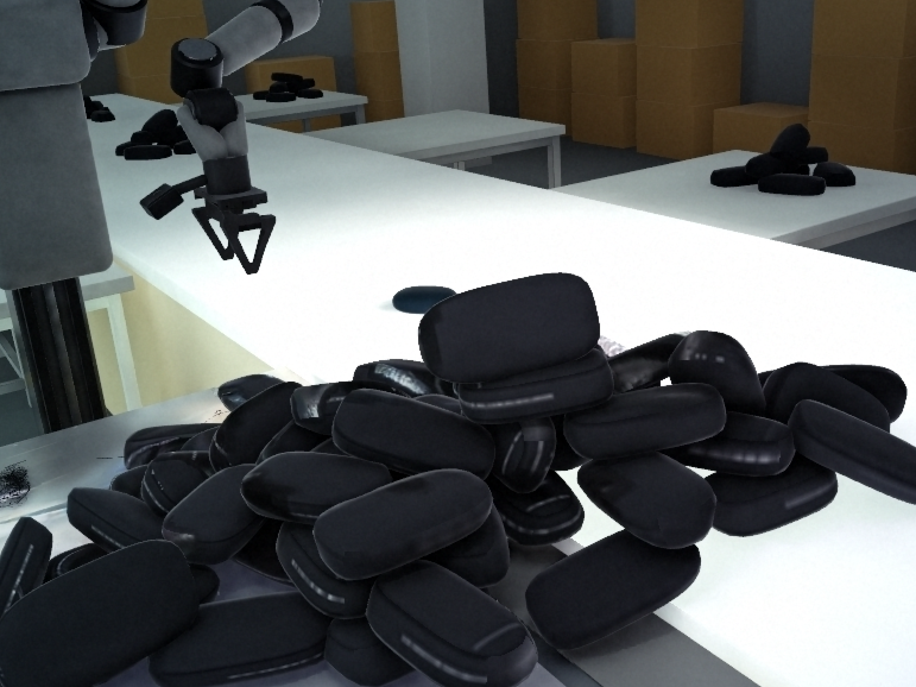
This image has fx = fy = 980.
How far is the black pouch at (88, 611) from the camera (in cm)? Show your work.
Real size ≈ 8.2 cm
Endpoints: (68, 571), (117, 671)
Size in the image = √((117 - 68)² + (671 - 571)²) = 111 px
Distance from the camera = focal length × real size / size in the image = 980 × 8.2 / 111 = 72.4 cm
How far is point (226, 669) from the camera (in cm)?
73.3
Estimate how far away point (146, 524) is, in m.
0.89
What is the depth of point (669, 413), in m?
0.85
